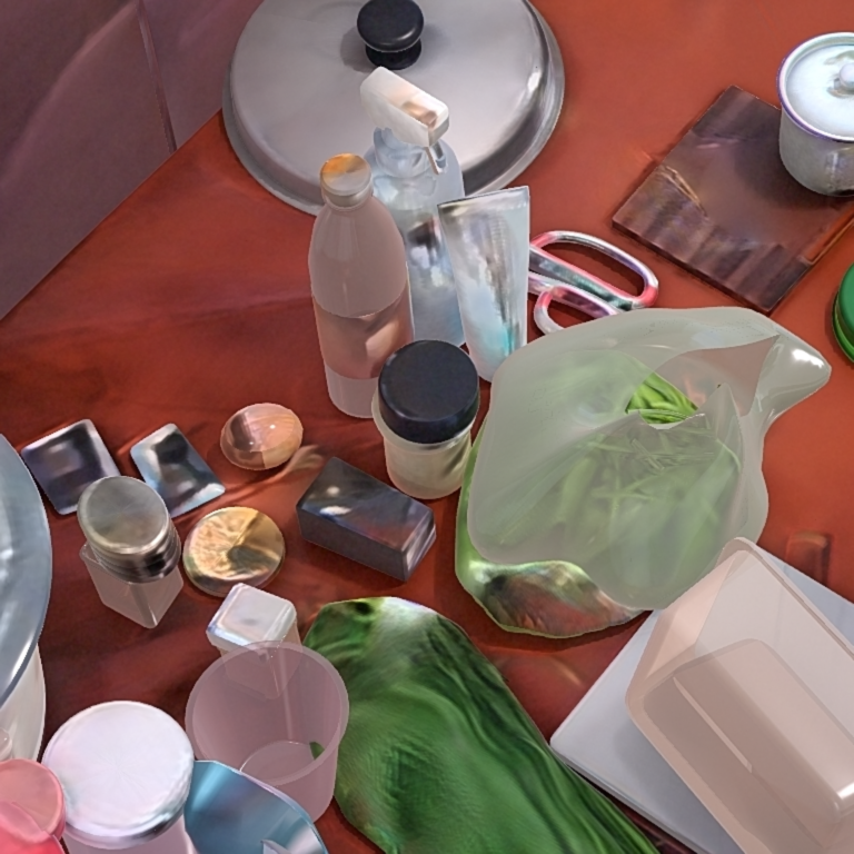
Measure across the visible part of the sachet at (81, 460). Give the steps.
Actual size ≈ 5.0 cm
Edges: (40, 484), (105, 447)
Size in pixels = √((105 - 40)² + (484 - 447)²) = 75 px
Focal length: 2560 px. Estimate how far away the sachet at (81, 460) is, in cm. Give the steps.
Distance from the camera = focal length · actual size / size in pixels = 2560 · 5.0 / 75 = 170.7 cm
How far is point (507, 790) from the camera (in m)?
1.528
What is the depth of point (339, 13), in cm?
185.6
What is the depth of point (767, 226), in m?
1.775
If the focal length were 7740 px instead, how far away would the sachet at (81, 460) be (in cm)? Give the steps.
Distance from the camera = focal length · actual size / size in pixels = 7740 · 5.0 / 75 = 516.0 cm
